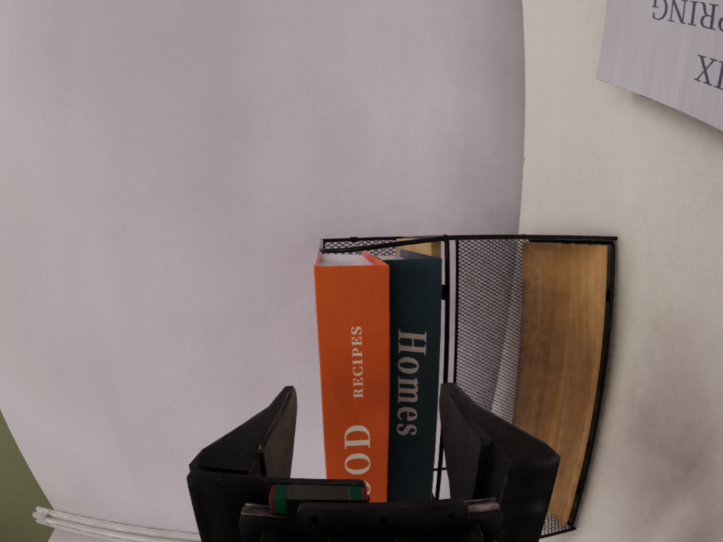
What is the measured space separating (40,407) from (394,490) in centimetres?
69.7

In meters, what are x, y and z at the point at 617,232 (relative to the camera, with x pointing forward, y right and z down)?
(0.298, 0.220, -0.034)

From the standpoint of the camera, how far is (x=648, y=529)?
218mm

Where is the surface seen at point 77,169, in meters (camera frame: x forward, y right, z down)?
(0.452, -0.394, -0.145)

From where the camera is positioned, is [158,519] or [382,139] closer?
[382,139]

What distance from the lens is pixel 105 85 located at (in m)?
0.42

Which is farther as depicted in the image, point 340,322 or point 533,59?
point 533,59

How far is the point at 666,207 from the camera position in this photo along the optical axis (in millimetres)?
237

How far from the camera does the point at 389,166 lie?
499 millimetres

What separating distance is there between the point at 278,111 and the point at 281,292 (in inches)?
9.36

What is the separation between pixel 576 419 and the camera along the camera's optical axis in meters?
0.33

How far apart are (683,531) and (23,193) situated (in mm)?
847

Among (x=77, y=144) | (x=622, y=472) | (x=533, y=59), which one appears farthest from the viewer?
(x=77, y=144)

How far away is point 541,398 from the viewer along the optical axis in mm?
396

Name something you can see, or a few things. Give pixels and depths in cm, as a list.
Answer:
- orange book [355,380]: 22.5 cm
- black wire shelf [564,322]: 35.9 cm

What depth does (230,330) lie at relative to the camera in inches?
21.49

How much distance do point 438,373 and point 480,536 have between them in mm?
173

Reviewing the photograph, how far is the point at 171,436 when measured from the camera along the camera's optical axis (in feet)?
1.95
